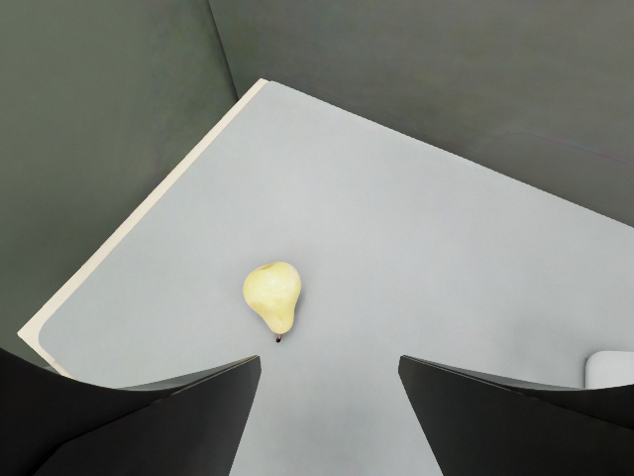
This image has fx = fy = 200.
**Give the two-axis move, ignoring depth, that centers the gripper on pixel <332, 463>. Spell it out.**
right one centimetre / down twenty-two centimetres

**Give the two-axis move, ignoring depth, that centers the gripper on pixel <318, 373>. Spell it out.**
left zero centimetres / down fifteen centimetres

**Fingertips to the yellow fruit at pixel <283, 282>, what's the distance? Spell it out.**
fourteen centimetres

**how far till the fingertips are even with pixel <332, 463>
Spell it out.**
six centimetres

**side-to-side offset of pixel <530, 350> from fingertips
Spell it out.**
right twenty-eight centimetres

**Pixel <318, 373>: how far in front of the fingers, along the direction the hand points? Spell it out.**
eleven centimetres

**Please estimate how far pixel <530, 350> lies ahead of the gripper tips along its pointing axis. Spell it out.**
thirteen centimetres

